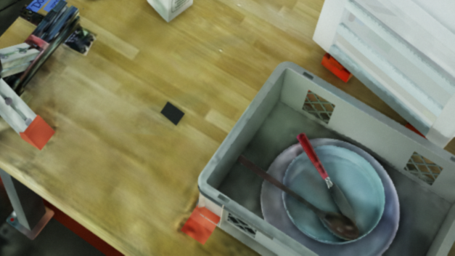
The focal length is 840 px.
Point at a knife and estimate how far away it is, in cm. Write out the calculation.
Position in the image: (304, 143)
Endpoints: (300, 133), (354, 223)
Size in the image = √((354 − 300)² + (223 − 133)²) = 105 px
Actual size ≈ 18.0 cm
Depth = focal length × actual size / size in the image = 840 × 18.0 / 105 = 144.0 cm
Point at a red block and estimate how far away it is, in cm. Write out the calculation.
Position in the image: (336, 69)
Endpoints: (323, 57), (348, 79)
Size in the image = √((348 − 323)² + (79 − 57)²) = 33 px
Actual size ≈ 6.4 cm
Depth = focal length × actual size / size in the image = 840 × 6.4 / 33 = 162.9 cm
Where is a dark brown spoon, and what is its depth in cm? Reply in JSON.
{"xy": [327, 220], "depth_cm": 146.0}
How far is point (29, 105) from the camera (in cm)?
157.8
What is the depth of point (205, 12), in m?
1.694
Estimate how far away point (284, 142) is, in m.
1.547
